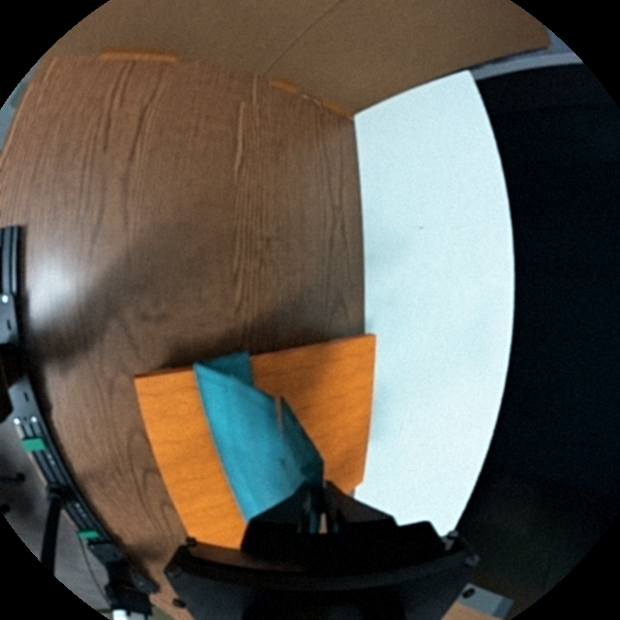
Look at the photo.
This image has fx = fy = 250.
### Estimate the camera's range to the point at (128, 305). Give it in mm.
326

### I'd like the distance from the camera to the point at (480, 139). Give it in mm.
353

### Now determine: the point at (490, 389) or the point at (183, 165), which is farther from the camera?
point at (490, 389)

### What's the camera depth reading for the point at (151, 470) (mm)?
345

### Could you check if the point at (457, 418) is closer to the camera than 990mm? Reply YES or NO.
YES

### What depth would a depth sensor at the camera report for the point at (178, 534) (mm)?
364

